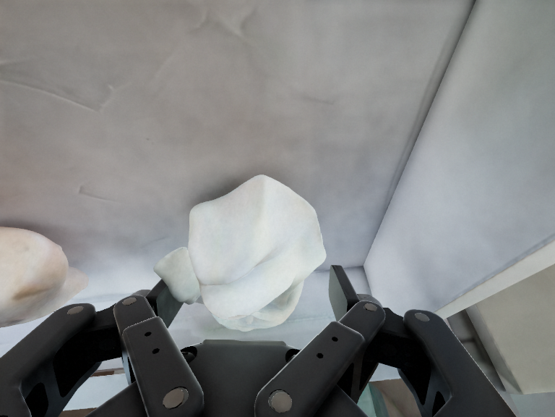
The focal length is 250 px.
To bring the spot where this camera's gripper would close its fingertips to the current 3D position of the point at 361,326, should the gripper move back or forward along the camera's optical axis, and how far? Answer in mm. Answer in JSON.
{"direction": "back", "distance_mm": 71}

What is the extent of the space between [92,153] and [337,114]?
115 mm

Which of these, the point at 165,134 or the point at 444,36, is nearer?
the point at 444,36

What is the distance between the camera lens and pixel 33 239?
14.7 cm

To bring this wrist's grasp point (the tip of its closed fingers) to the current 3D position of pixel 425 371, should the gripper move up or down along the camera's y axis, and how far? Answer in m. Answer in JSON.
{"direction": "down", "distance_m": 0.023}

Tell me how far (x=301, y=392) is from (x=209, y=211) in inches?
3.59

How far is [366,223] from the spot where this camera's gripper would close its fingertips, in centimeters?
8.7

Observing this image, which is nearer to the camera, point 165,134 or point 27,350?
point 27,350

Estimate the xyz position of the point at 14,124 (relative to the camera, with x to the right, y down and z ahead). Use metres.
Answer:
(-0.108, -0.035, 0.101)

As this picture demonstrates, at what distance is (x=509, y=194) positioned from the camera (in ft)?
0.25

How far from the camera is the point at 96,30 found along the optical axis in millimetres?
78

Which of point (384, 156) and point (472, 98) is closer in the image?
point (472, 98)

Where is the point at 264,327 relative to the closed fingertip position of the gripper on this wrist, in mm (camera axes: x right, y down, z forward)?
(3, 36, -7)

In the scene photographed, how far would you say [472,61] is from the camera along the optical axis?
84mm

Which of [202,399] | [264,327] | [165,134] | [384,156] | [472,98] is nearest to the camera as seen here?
[202,399]

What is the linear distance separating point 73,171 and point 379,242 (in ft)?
0.67

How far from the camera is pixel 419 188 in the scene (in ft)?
0.42

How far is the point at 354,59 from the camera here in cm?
9.1

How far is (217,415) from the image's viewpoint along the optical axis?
6.3 cm

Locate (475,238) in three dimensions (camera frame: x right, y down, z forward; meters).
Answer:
(0.075, 0.011, 0.093)

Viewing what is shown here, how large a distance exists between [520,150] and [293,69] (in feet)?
0.25

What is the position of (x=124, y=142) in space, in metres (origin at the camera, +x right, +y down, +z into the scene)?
(-0.070, -0.030, 0.112)

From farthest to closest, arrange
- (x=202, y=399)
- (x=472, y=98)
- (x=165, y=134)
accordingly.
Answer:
(x=165, y=134) > (x=472, y=98) > (x=202, y=399)

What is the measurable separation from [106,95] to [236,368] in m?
0.11

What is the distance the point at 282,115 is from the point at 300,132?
0.49 inches

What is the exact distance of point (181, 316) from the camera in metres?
0.25

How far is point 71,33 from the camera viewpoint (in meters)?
0.08
